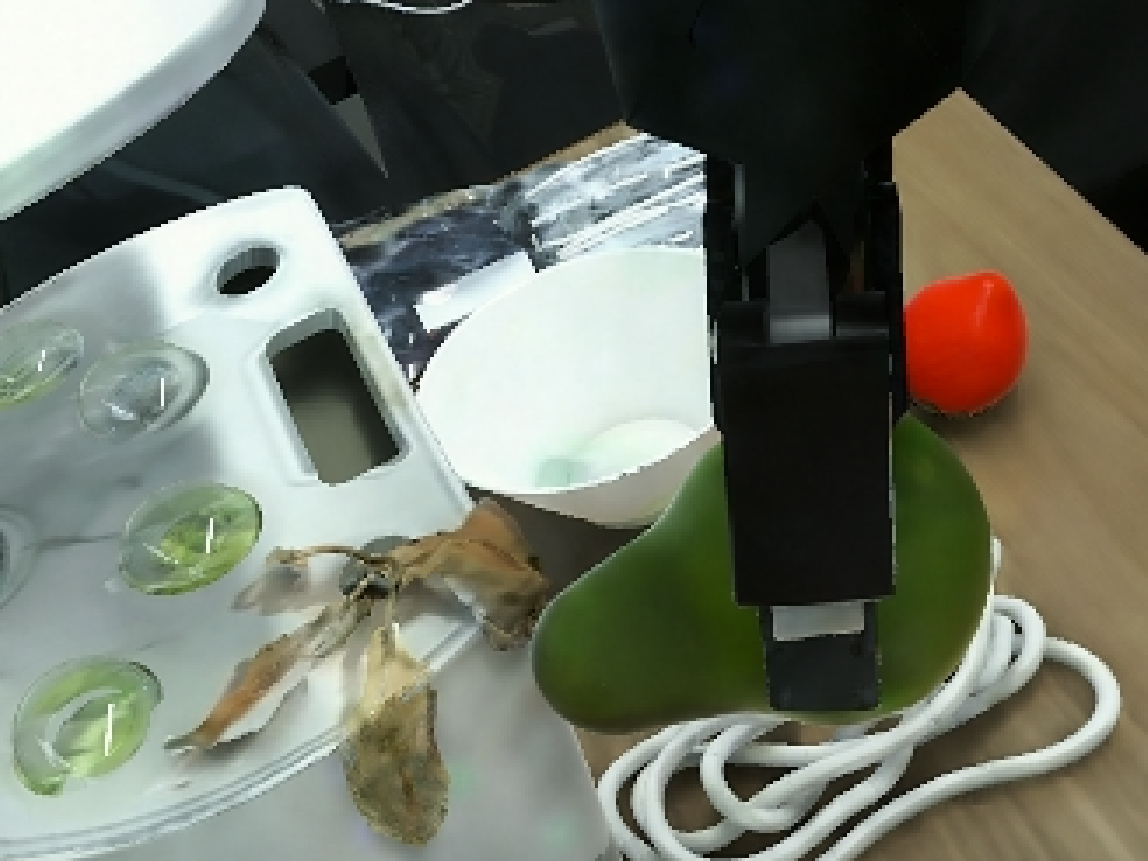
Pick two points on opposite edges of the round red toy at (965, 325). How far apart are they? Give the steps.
Actual size ~ 4.5 cm
Opposite edges: (963, 276), (971, 415)
Apparent size = sqrt((971 - 963)**2 + (415 - 276)**2) = 139 px
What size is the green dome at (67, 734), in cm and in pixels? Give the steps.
Actual size ~ 4.1 cm
Opposite edges: (21, 781), (139, 663)
Apparent size = sqrt((139 - 21)**2 + (781 - 663)**2) = 167 px
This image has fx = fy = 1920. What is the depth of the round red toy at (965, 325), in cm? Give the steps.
Distance = focal length * actual size / apparent size = 1920 * 4.5 / 139 = 62.2 cm
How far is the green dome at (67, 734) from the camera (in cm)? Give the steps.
Distance = focal length * actual size / apparent size = 1920 * 4.1 / 167 = 47.1 cm
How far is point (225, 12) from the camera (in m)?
0.351
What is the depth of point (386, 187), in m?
1.261
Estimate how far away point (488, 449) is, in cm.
66.7
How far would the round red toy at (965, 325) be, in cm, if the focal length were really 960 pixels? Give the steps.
Distance = focal length * actual size / apparent size = 960 * 4.5 / 139 = 31.1 cm
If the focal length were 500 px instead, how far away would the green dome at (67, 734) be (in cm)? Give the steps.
Distance = focal length * actual size / apparent size = 500 * 4.1 / 167 = 12.3 cm
